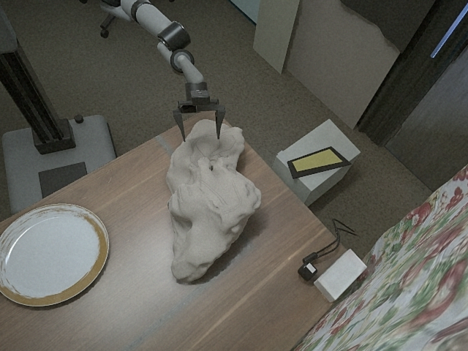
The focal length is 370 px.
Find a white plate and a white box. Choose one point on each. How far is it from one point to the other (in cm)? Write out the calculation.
White plate: pixel (66, 265), depth ≈ 93.1 cm
White box: pixel (316, 174), depth ≈ 187.8 cm
Difference in the image plane ≈ 75.9 cm
Depth difference = 187.8 - 93.1 = 94.7 cm
Straight-line distance = sqrt(difference in the image plane^2 + depth difference^2) = sqrt(75.9^2 + 94.7^2) = 121.4 cm
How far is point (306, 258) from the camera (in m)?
1.035
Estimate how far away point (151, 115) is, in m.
2.223
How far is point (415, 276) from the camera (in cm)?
51.7
